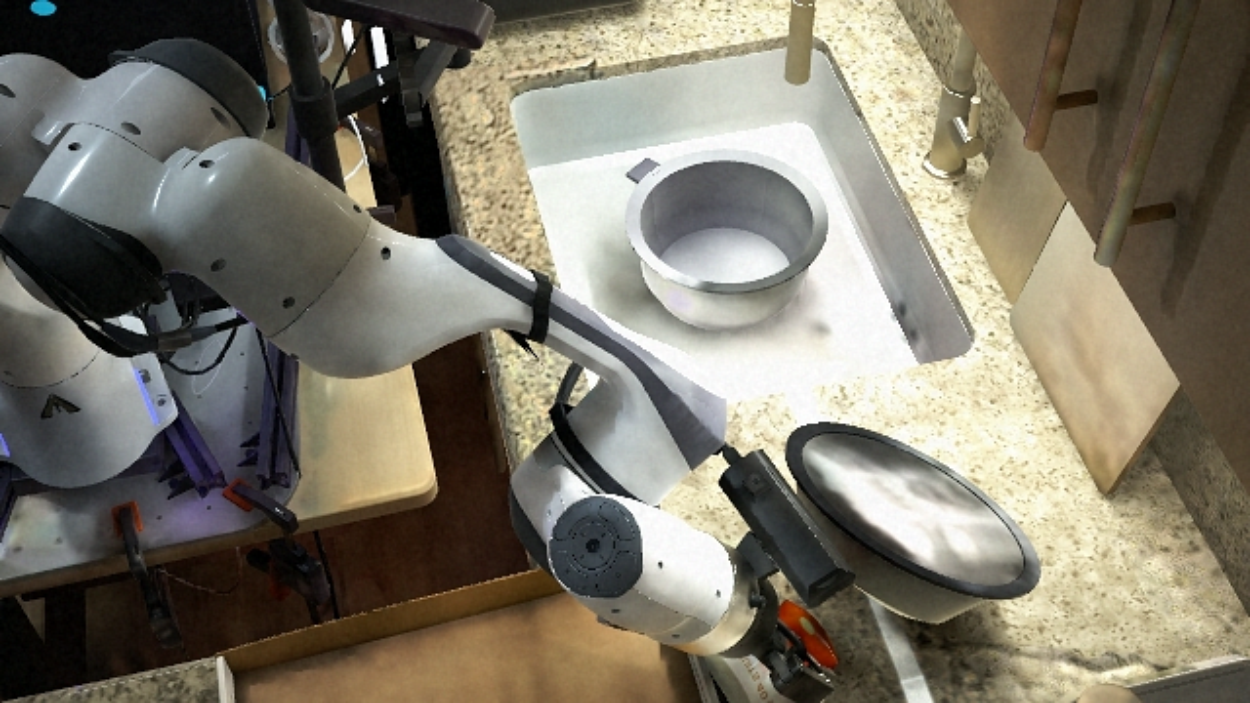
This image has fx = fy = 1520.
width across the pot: 0.23 m
